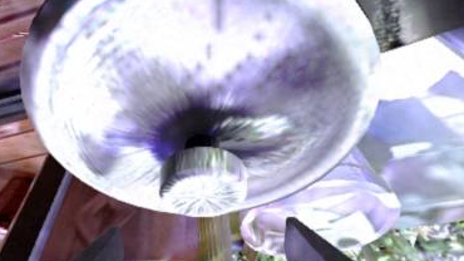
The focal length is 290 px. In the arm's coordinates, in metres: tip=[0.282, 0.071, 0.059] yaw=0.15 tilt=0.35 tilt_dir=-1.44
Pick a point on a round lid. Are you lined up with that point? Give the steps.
Round lid: pixel (220, 106)
Going straight down, the gripper lands at: (202, 186)
Gap right in the picture ~ 0.009 m
Gap up in the picture ~ 0.019 m
Picture right, in the arm's axes = (cos(yaw), sin(yaw)) = (cos(0.15), sin(0.15)) = (0.989, 0.149)
Picture up, in the arm's axes = (-sin(yaw), cos(yaw)) = (-0.149, 0.989)
Move = gap right * picture right + gap up * picture up = 0.009 * (0.989, 0.149) + 0.019 * (-0.149, 0.989) = (0.006, 0.020) m
Target = tip + move = (0.282, 0.071) + (0.006, 0.020) = (0.288, 0.091) m
Length of the move = sqrt(0.006**2 + 0.020**2) = 0.021 m
Lined up (within 0.02 m)? 0.021 >= 0.02, so no
